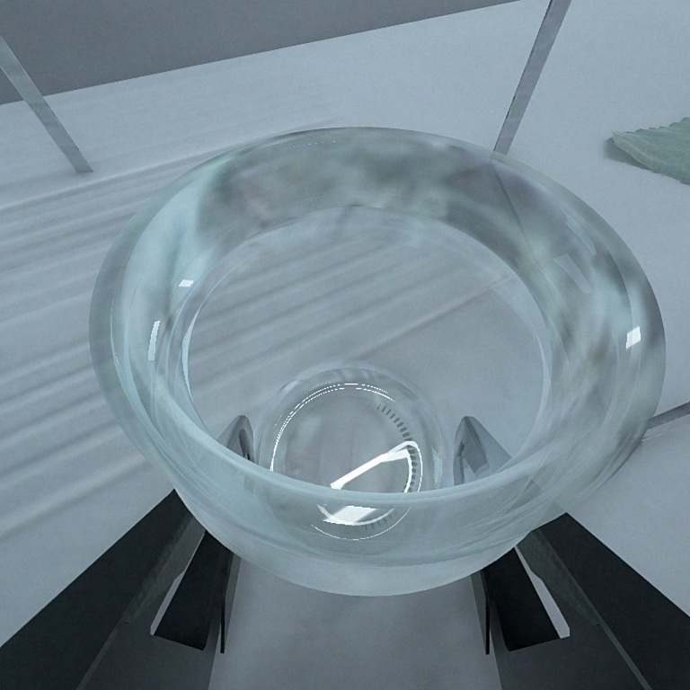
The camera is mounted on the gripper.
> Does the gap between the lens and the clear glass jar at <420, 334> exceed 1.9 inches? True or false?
true
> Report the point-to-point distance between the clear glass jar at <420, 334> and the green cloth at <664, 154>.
12.1 inches
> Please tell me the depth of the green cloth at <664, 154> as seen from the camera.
9.9 inches
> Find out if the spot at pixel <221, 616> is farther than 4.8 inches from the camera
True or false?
false
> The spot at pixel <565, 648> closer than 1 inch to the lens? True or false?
false
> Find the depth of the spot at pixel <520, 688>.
3.0 inches
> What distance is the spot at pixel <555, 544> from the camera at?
2.5 inches
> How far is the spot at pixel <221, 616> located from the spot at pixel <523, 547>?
3.2 inches
